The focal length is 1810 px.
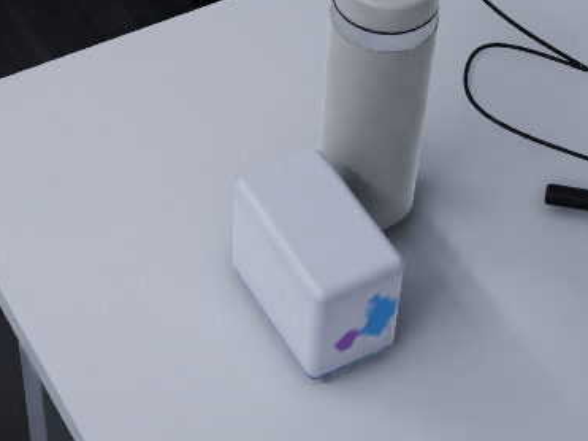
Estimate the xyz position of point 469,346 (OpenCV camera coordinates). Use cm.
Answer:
(11.4, 8.2, 118.4)

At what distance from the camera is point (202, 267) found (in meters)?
1.216

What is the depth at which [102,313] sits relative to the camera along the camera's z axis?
46.75 inches

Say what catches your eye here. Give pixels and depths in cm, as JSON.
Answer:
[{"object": "flask", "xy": [355, 119], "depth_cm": 115.4}]

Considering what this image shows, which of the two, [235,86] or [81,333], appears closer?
[81,333]

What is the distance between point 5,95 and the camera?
1.308 m

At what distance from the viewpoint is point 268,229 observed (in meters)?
1.124

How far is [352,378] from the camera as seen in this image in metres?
1.164

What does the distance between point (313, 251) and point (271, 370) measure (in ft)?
0.322

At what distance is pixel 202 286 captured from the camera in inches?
47.46

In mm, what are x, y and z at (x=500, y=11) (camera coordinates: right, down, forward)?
(157, -159, 1381)

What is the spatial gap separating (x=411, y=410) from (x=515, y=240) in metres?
0.161

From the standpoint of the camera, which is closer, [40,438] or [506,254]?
[506,254]

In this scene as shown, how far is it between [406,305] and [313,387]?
92mm

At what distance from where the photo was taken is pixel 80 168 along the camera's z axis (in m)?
1.267

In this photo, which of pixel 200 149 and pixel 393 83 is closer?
pixel 393 83

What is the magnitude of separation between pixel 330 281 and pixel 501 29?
0.359 m

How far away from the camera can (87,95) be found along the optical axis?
4.304 feet
